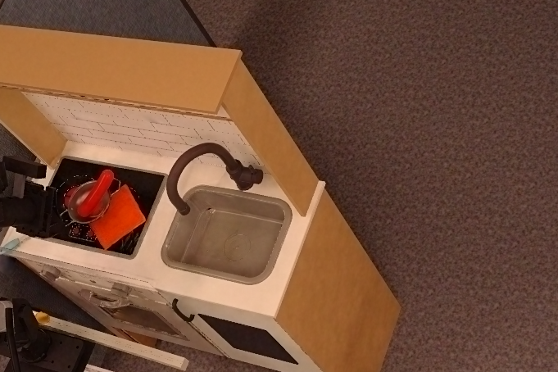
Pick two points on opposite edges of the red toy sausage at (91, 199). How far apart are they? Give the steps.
Physical span ≈ 11.4 cm
Endpoints: (81, 216), (111, 171)
Span in the image = √((111 - 81)² + (216 - 171)²) = 54 px
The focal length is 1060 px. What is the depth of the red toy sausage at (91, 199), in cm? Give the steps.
Distance = focal length × physical span / span in the image = 1060 × 11.4 / 54 = 223.8 cm
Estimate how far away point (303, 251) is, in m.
2.004
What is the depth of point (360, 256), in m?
2.255
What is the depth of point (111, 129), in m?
2.151
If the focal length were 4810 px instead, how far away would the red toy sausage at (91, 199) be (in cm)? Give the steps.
Distance = focal length × physical span / span in the image = 4810 × 11.4 / 54 = 1015.4 cm
